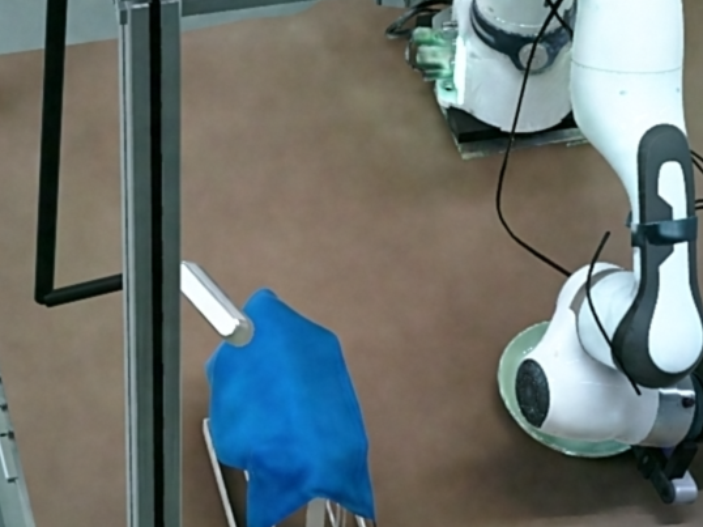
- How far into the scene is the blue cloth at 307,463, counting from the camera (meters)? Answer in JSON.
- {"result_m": 3.44}
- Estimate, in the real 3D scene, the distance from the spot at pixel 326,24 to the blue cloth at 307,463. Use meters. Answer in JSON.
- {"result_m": 0.86}
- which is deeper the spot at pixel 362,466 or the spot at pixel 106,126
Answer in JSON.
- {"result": "spot at pixel 106,126"}
